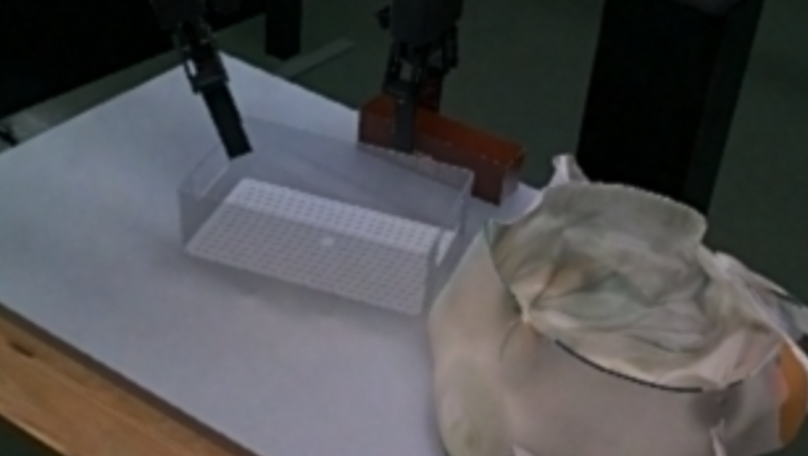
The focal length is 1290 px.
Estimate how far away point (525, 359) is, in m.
1.059
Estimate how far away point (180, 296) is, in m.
1.203
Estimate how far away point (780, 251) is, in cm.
252.8
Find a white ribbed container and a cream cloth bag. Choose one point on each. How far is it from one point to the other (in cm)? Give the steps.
White ribbed container: pixel (377, 233), depth ≈ 130.6 cm
Cream cloth bag: pixel (590, 272), depth ≈ 125.1 cm
Difference across the image ≈ 21.4 cm
Depth difference = 130.6 - 125.1 = 5.5 cm
Distance = sqrt(difference across the image^2 + depth difference^2) = sqrt(21.4^2 + 5.5^2) = 22.1 cm
